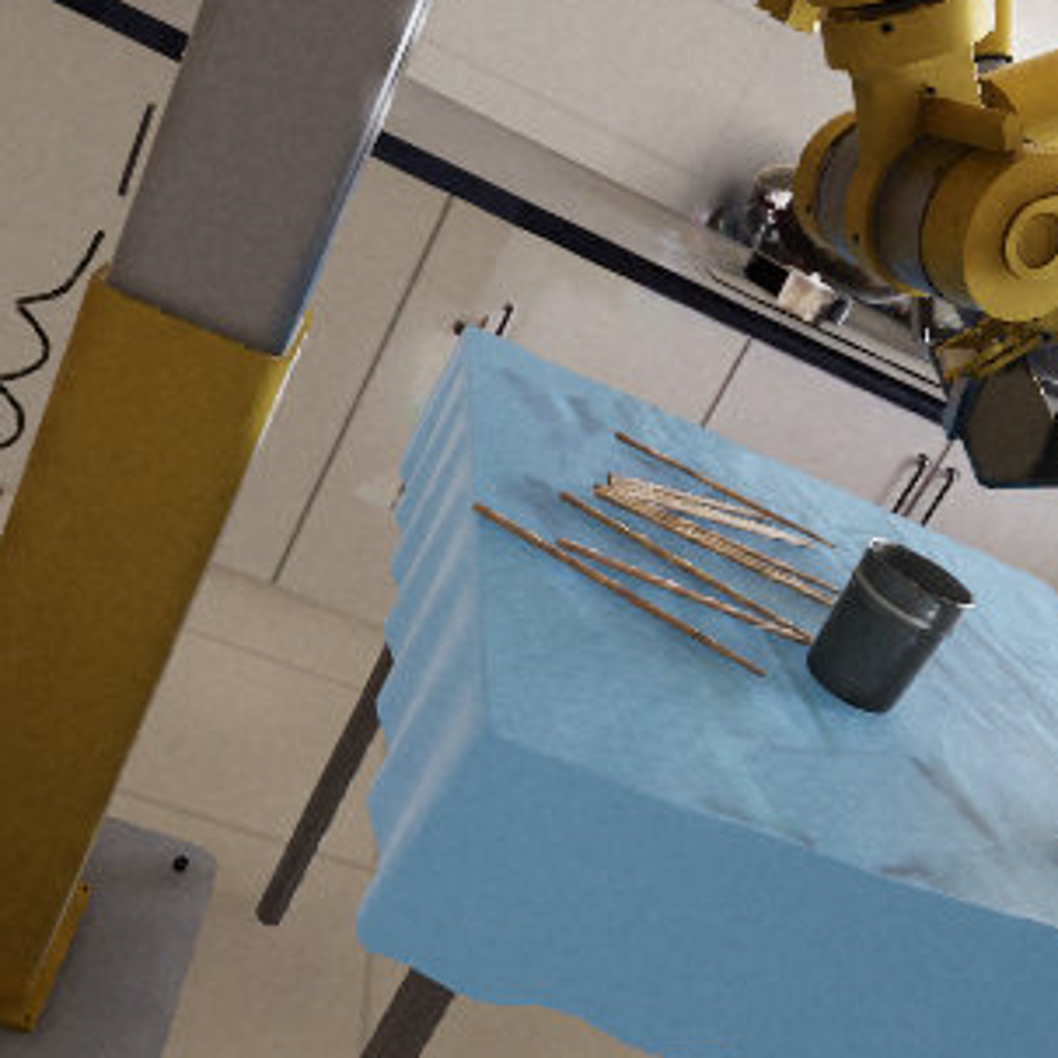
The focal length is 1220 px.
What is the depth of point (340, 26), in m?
0.852
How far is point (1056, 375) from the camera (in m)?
2.212
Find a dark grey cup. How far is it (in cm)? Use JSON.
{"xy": [888, 619], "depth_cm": 83.1}
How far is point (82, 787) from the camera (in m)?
1.076
